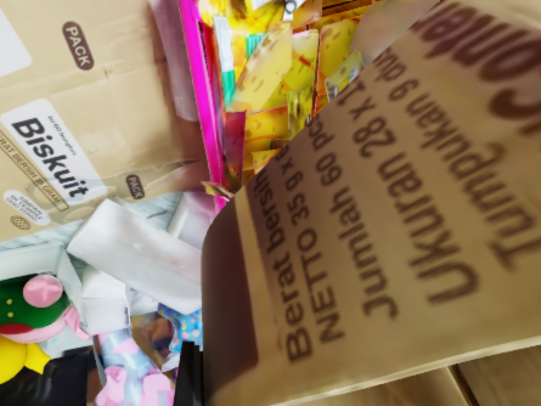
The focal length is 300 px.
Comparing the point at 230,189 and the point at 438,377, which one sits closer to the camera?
the point at 438,377

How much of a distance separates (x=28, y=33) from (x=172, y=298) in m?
0.30

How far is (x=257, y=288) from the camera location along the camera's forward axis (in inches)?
2.96

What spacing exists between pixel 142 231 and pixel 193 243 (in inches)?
2.88

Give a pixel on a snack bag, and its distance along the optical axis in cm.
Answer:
(251, 46), 19.9 cm

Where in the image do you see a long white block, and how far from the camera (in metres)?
(107, 227), 0.282 metres

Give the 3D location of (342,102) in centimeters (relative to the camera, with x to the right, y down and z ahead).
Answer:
(1.4, -2.3, 7.4)

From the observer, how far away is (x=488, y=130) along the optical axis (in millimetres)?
53

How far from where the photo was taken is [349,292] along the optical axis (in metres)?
0.06

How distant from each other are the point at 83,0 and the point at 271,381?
0.911 feet

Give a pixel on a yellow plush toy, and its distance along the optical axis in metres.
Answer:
(9,356), 0.298 metres

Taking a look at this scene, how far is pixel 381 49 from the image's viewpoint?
23.8 centimetres

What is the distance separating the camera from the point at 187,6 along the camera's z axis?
0.18 meters

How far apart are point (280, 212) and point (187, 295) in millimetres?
304

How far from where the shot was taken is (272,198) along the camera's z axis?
8.0cm

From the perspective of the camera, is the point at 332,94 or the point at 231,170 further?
the point at 231,170

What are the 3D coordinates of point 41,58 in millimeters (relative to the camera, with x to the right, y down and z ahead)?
(-192, -122, 207)

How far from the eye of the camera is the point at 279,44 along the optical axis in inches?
8.10

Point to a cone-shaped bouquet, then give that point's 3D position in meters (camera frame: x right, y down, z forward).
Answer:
(129, 382), at (-0.183, 0.229, 0.347)

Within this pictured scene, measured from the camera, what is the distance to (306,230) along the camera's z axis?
68mm

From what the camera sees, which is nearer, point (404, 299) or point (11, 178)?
point (404, 299)
